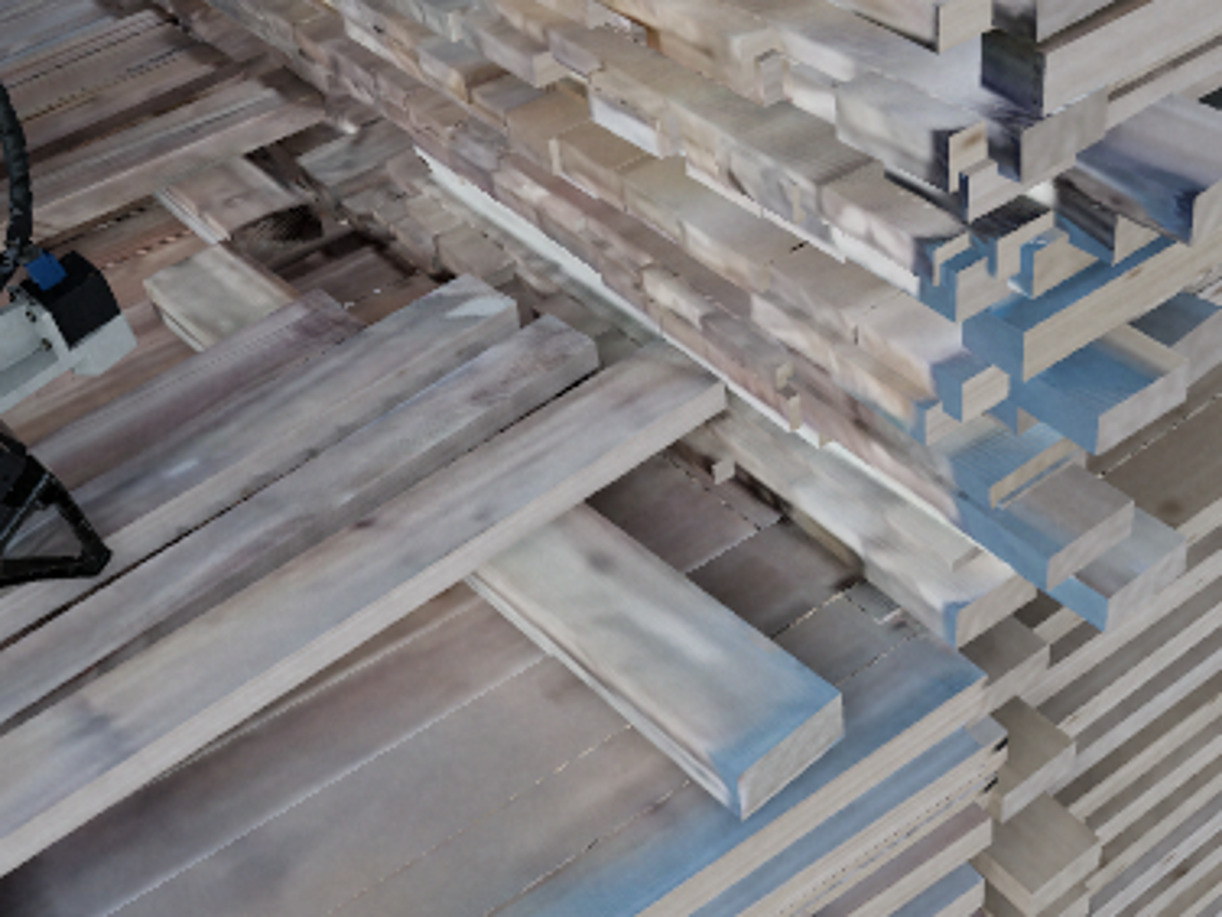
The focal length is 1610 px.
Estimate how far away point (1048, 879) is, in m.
0.785
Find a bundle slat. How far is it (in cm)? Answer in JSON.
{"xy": [255, 121], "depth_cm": 109.1}
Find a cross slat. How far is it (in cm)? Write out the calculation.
Location: (745, 707)
Endpoints: (613, 705), (708, 594)
Size in pixels = √((708 - 613)² + (705 - 594)²) = 146 px
Real size ≈ 6.4 cm
Distance from the camera = focal length × real size / size in pixels = 1610 × 6.4 / 146 = 70.6 cm
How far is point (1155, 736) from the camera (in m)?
0.917
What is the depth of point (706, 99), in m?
0.706
